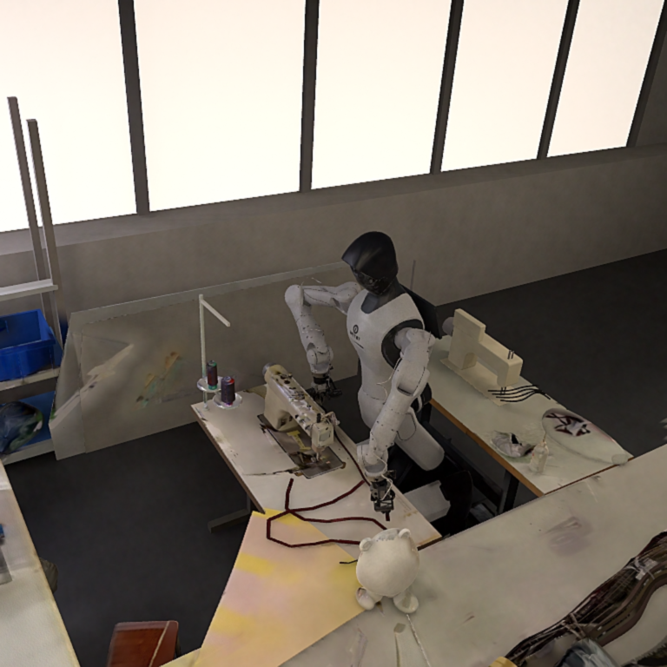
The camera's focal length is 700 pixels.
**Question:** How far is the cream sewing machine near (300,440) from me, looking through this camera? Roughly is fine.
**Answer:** About 3.1 m from the camera.

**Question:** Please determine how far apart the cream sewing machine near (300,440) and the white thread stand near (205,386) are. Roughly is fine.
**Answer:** Roughly 0.5 m.

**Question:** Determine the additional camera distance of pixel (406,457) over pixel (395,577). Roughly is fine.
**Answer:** I'd say 1.2 m.

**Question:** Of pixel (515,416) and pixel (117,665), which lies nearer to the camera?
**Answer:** The closer one is pixel (117,665).

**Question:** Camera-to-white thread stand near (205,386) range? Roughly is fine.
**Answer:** Somewhere near 3.1 m.

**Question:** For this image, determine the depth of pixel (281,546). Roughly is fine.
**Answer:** Depth: 2.5 m.

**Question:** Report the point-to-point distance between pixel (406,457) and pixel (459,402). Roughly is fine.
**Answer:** It comes to 0.4 m.

